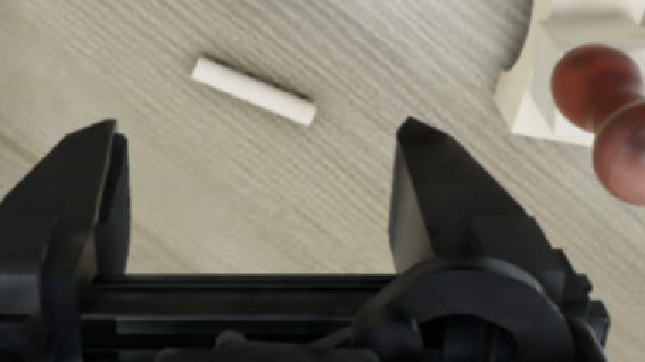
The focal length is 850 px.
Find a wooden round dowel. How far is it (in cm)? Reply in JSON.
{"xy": [228, 82], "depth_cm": 31.4}
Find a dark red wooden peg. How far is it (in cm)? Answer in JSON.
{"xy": [634, 156], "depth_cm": 20.0}
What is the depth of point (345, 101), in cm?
32.4
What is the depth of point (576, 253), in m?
0.344
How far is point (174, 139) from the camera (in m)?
0.335
